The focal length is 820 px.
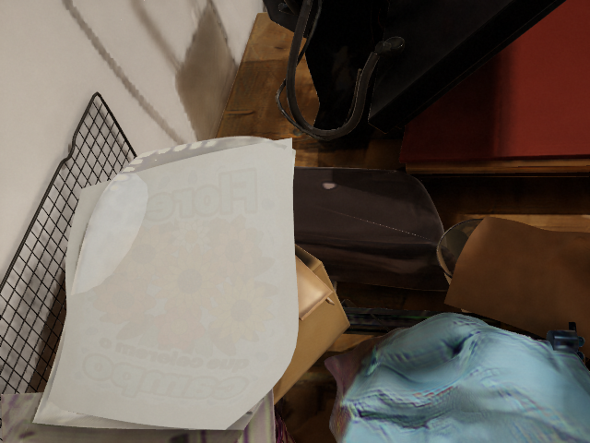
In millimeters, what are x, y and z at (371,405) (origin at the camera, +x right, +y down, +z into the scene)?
(65, 156, 698)

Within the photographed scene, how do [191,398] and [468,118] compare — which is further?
[468,118]

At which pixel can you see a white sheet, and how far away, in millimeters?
[152, 346], 646 millimeters

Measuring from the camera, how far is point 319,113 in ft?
3.383

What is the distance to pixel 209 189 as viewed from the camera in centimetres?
72.8

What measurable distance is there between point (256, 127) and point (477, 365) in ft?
1.836

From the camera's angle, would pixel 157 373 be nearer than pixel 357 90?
Yes

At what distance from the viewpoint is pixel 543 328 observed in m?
0.729

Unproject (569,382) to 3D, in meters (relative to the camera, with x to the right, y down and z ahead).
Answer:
(0.209, 0.123, 0.626)

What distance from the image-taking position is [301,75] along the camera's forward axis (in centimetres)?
116.1

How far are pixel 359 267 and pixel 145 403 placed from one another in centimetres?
32.7

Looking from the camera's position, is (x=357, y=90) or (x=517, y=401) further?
(x=357, y=90)

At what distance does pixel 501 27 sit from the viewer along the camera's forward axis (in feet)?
2.380

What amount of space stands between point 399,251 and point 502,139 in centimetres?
18.5

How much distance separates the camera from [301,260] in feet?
2.255

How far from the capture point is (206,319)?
0.649 metres

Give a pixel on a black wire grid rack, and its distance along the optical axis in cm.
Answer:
(45, 195), 75.5 cm

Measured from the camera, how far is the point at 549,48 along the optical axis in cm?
96.4

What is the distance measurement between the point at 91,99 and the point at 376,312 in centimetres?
35.5
